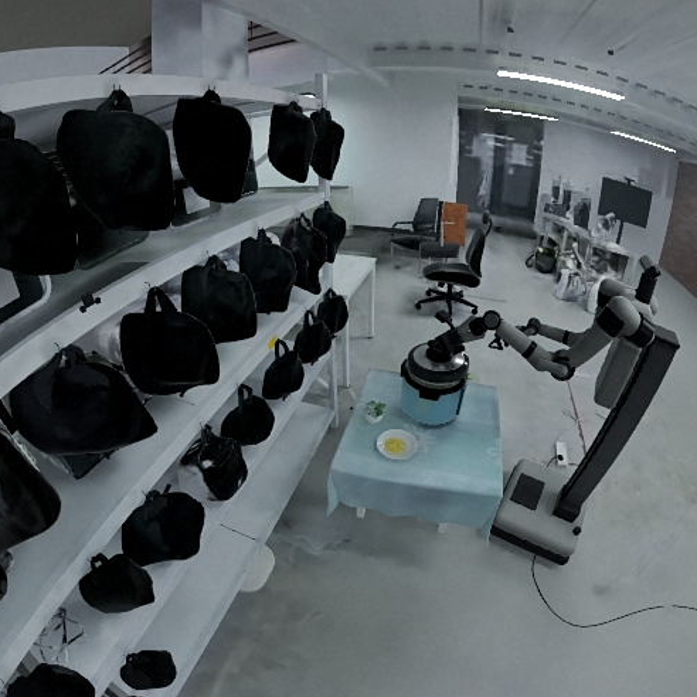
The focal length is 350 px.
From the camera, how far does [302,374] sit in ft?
4.408

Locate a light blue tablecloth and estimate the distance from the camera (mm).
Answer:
(421, 480), 1127 mm

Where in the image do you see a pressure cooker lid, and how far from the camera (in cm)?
[428,366], 123.0 cm

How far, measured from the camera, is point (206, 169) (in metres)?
0.702

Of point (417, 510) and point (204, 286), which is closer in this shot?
point (204, 286)

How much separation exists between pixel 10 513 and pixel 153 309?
19.29 inches

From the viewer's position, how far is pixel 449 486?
1099 millimetres

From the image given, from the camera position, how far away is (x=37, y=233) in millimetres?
339

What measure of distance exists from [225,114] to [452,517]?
1.463m

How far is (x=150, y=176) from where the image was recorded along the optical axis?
1.671 ft

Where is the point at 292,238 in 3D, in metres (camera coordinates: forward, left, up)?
(1.242, 0.208, 0.409)

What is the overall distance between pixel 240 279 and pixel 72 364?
46.3 centimetres

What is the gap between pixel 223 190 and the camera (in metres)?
0.757

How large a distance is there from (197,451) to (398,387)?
945 mm

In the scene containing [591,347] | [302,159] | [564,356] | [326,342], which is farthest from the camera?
[326,342]

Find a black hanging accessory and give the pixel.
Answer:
(111, 153)

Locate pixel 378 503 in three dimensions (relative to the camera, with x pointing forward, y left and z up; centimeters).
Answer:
(123.1, -11.7, -59.0)

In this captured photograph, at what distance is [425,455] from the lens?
48.15 inches

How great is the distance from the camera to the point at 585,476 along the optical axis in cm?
121.6

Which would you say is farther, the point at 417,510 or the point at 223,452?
the point at 417,510
